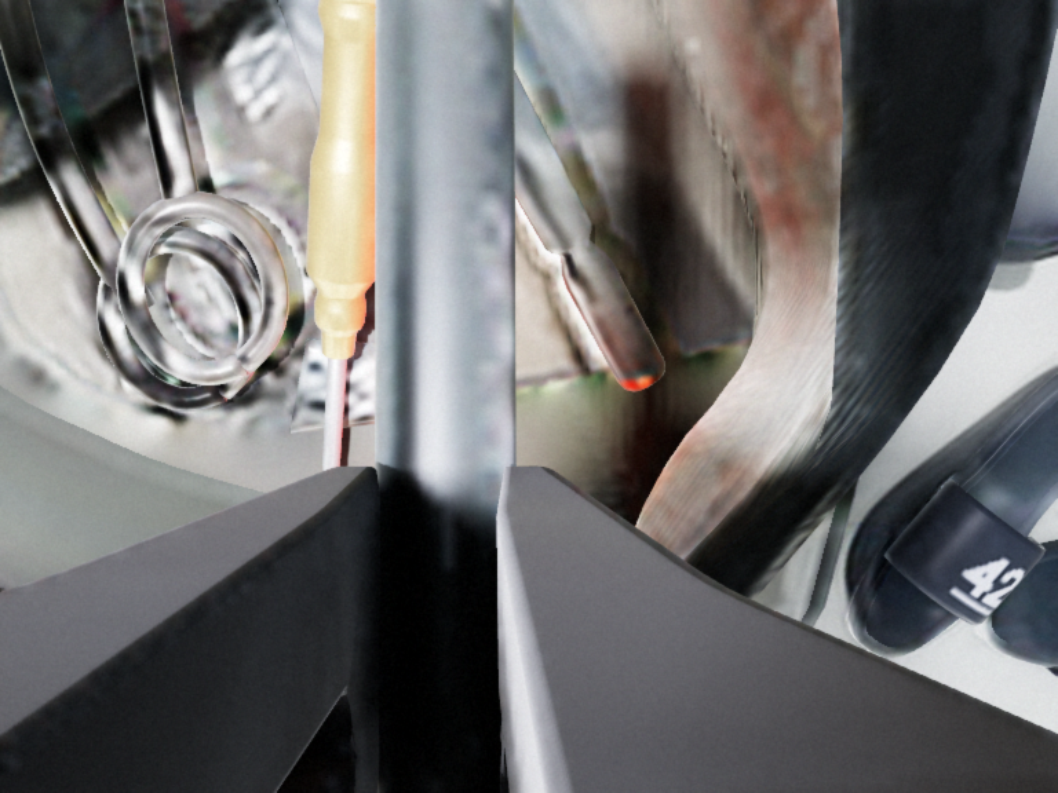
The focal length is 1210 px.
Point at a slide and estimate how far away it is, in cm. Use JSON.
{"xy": [980, 538], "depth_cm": 86.8}
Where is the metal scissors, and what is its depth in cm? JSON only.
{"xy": [18, 30], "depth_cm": 15.7}
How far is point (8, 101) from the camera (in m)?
0.16
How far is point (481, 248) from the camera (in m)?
0.07
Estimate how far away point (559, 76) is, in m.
0.17
